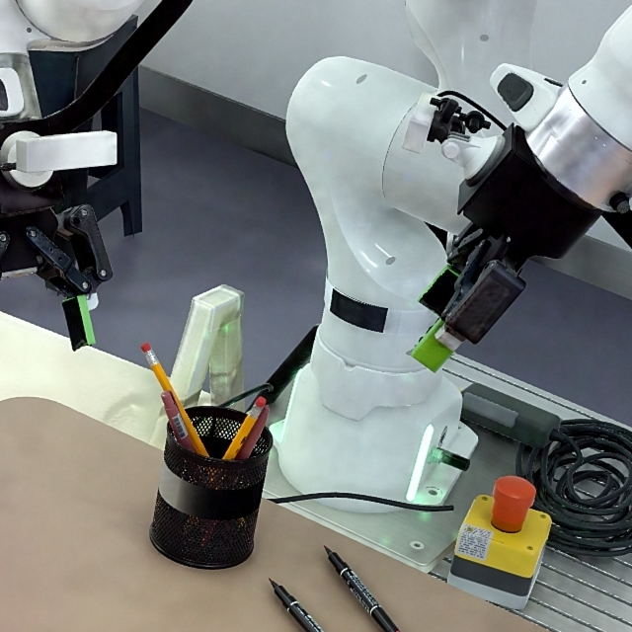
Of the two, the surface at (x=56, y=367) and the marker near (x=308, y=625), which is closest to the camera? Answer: the marker near (x=308, y=625)
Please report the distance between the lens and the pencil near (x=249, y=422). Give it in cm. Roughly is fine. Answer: ~161 centimeters
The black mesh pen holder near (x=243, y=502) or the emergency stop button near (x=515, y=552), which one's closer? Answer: the black mesh pen holder
